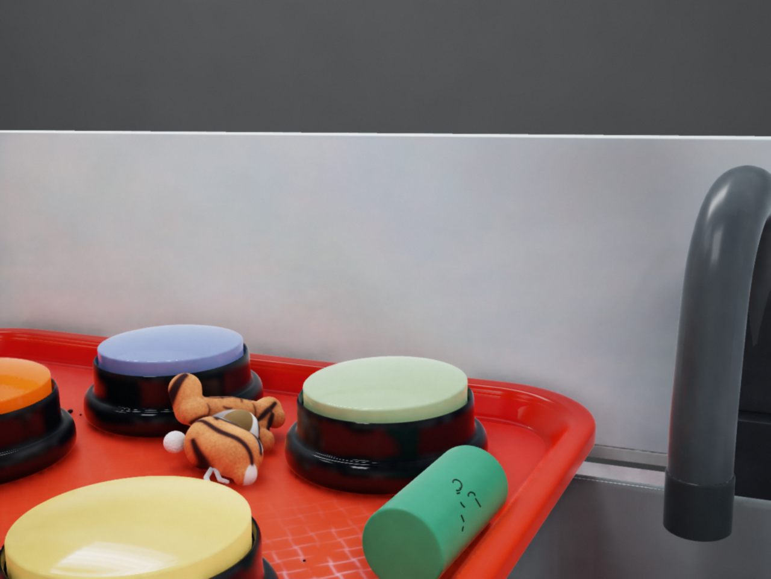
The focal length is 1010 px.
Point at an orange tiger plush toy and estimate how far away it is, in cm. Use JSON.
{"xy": [231, 432], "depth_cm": 41.5}
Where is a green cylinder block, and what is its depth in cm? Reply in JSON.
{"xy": [447, 518], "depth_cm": 32.3}
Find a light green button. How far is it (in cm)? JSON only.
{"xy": [404, 404], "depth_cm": 39.9}
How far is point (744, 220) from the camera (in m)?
0.353
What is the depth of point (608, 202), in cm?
46.7
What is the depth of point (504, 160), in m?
0.482
